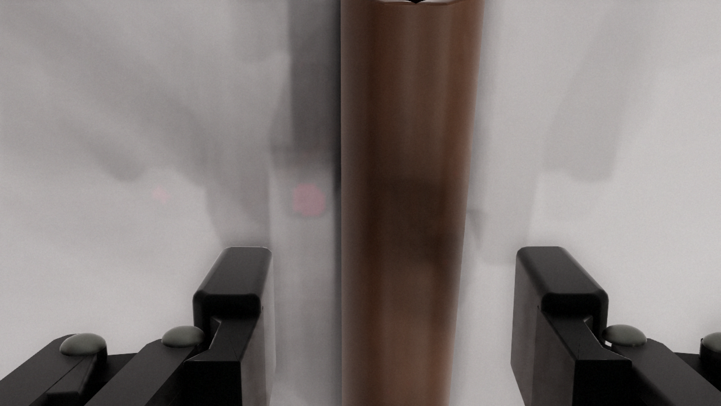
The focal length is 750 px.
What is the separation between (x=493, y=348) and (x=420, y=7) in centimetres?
6.8

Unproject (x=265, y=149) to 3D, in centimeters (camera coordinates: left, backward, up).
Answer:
(1.4, -11.2, 0.8)

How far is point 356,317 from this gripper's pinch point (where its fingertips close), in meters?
0.007

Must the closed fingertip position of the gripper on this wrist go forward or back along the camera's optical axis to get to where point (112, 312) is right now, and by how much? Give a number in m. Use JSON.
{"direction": "forward", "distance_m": 0.022}

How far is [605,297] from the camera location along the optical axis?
0.282 feet

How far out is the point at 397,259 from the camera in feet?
0.328

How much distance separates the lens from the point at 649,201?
0.116 metres

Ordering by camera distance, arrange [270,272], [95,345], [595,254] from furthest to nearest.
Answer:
[595,254] → [270,272] → [95,345]

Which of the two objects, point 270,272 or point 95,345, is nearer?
point 95,345

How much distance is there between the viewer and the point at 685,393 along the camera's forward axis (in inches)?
2.71

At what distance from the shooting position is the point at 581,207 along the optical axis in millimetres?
116

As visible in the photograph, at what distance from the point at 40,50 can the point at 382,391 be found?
69 mm

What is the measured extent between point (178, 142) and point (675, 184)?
7.5cm

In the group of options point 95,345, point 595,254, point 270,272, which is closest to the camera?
point 95,345

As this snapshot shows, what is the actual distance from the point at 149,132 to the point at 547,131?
58 mm

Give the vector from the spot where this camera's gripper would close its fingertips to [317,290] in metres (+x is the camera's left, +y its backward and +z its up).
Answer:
(0.012, -0.020, 0.001)

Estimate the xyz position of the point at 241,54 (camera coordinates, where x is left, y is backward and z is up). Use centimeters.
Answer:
(1.6, -10.5, 2.1)

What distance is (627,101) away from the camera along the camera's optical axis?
0.108 meters

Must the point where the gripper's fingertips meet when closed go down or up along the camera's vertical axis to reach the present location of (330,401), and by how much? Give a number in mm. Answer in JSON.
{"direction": "down", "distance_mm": 21}

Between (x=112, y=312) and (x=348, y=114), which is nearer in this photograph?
(x=348, y=114)

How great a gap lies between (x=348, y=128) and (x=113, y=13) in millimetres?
36

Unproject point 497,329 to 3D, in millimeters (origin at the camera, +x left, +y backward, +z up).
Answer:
(-23, -128, -21)

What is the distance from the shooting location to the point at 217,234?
11.9 cm

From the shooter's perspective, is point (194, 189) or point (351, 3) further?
point (194, 189)

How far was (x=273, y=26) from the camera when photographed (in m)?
0.103

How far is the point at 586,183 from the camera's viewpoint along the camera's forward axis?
114 mm
